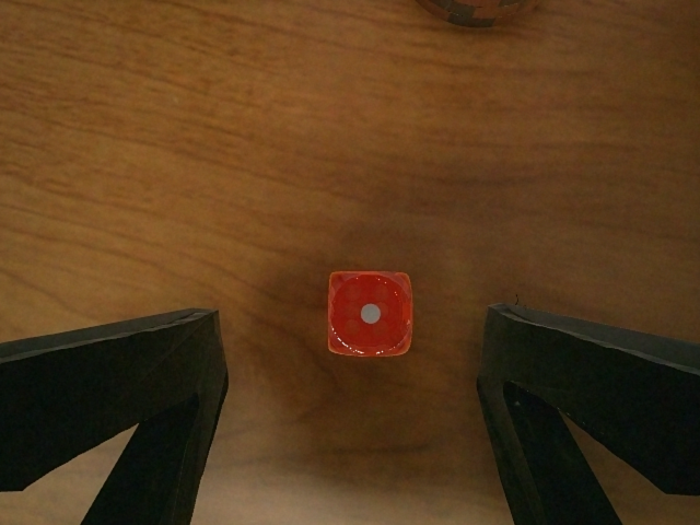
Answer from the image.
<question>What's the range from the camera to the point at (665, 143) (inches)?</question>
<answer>3.7</answer>
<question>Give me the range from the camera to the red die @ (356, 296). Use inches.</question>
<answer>2.9</answer>
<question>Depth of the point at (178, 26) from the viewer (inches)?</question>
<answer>3.8</answer>
